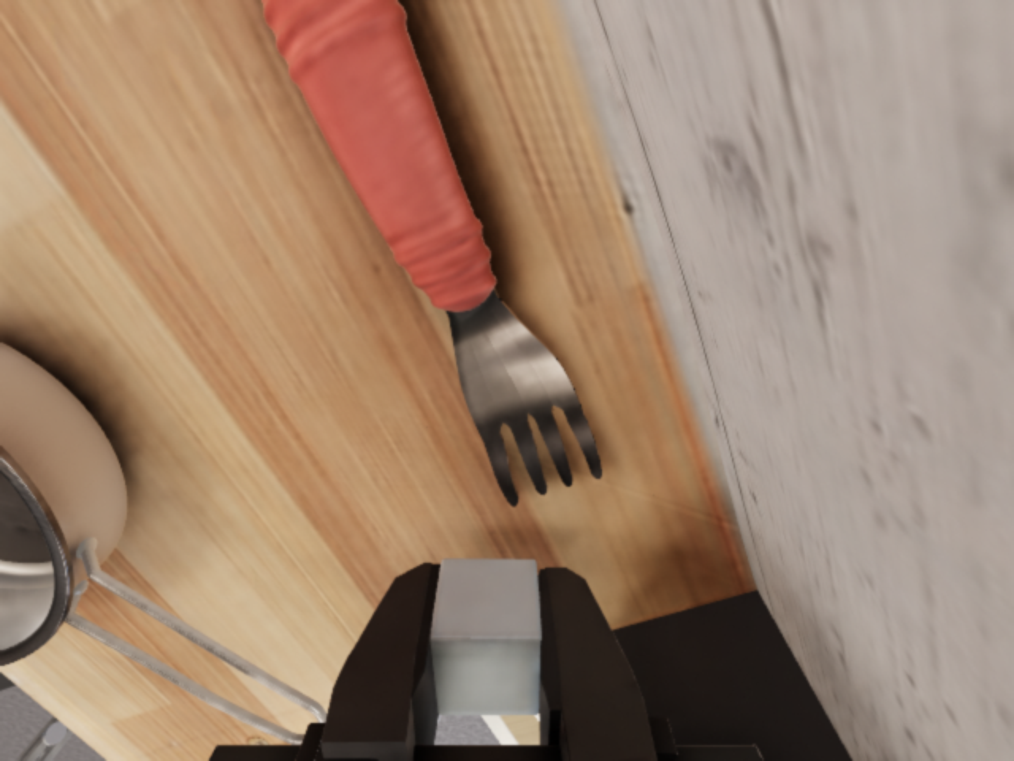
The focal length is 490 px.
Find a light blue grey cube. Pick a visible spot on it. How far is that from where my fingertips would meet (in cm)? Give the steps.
Where the fingertips would meet: pixel (490, 598), depth ≈ 12.7 cm
Light blue grey cube: pixel (471, 592), depth ≈ 11.1 cm
Ahead = object depth - fingertip depth = 11.1 - 12.7 = -1.6 cm
Right of the fingertips ≈ -0.4 cm
Down from the fingertips ≈ -0.9 cm
Total distance = sqrt(ahead^2 + right^2 + down^2) = sqrt((-1.6)^2 + (-0.4)^2 + (-0.9)^2) = 1.9 cm
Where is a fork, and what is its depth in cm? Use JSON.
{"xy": [350, 105], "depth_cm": 8.3}
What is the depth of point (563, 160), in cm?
10.0
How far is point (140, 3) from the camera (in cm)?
9.2
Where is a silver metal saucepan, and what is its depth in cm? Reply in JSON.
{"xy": [56, 487], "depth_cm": 11.1}
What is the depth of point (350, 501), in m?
0.136
